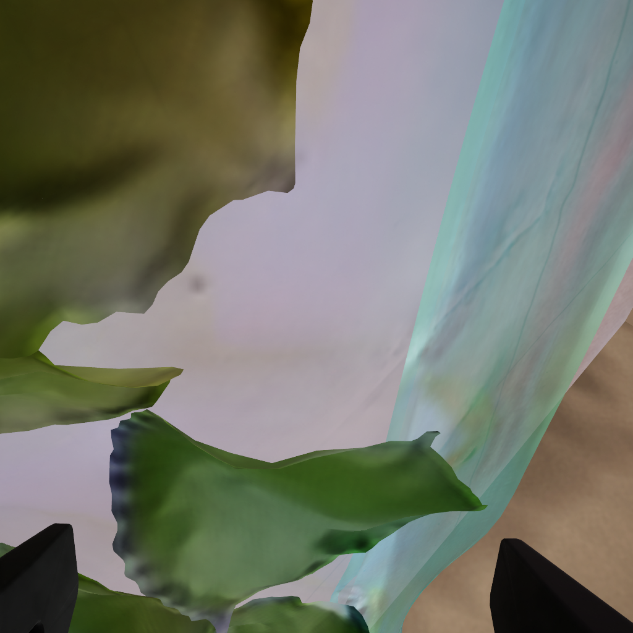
From the camera, how far is the spot at pixel 468,492? Answer in a sentence. -> From where the picture was taken, the spot at pixel 468,492 is about 0.098 m away.
What's the length of the vector from the spot at pixel 277,576 to the broad green leaf at pixel 201,536? Answer in a sentence. -> A straight line from the spot at pixel 277,576 to the broad green leaf at pixel 201,536 would be 0.016 m long.
For this image, determine the depth of the broad green leaf at pixel 201,536. Answer in a sentence. -> The estimated depth of the broad green leaf at pixel 201,536 from the camera is 0.127 m.
Give me the depth of the spot at pixel 242,190. Answer in a sentence. -> In camera coordinates, the spot at pixel 242,190 has a depth of 0.061 m.
Quick sanity check: the spot at pixel 38,389 more than 0.04 m out from the camera? -> Yes.
What's the camera depth reading for the spot at pixel 13,392? Answer in a sentence. -> The spot at pixel 13,392 lies at roughly 0.089 m from the camera.
How far is the spot at pixel 78,130 from the spot at pixel 468,492? Answer in a sentence. -> Between the spot at pixel 78,130 and the spot at pixel 468,492, the distance is 0.072 m.
Which would the camera see as farther away: the spot at pixel 72,246 or the spot at pixel 277,576? Answer in a sentence. -> Between the spot at pixel 72,246 and the spot at pixel 277,576, the greater distance from the camera belongs to the spot at pixel 277,576.
